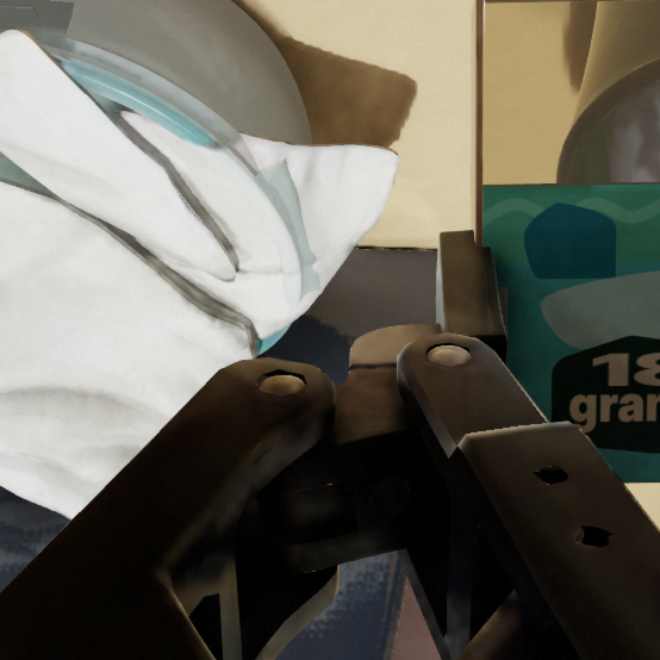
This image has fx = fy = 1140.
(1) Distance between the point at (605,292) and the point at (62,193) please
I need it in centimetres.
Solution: 24.3 cm
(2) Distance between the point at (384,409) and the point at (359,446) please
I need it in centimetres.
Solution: 0.7 cm
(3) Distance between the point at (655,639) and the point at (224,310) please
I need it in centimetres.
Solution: 31.9 cm
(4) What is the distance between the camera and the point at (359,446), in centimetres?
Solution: 12.0 cm
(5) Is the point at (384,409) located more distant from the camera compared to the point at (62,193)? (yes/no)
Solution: no
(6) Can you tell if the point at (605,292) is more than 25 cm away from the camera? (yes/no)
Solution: no
